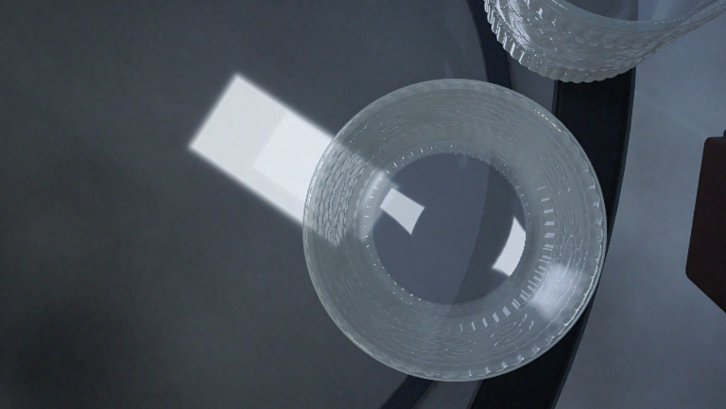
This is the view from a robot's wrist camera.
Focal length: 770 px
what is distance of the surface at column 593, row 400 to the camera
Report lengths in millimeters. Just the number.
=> 707
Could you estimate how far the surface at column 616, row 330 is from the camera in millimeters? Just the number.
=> 707
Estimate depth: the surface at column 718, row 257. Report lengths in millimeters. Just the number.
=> 93
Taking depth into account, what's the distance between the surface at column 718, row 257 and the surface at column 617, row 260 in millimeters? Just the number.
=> 646
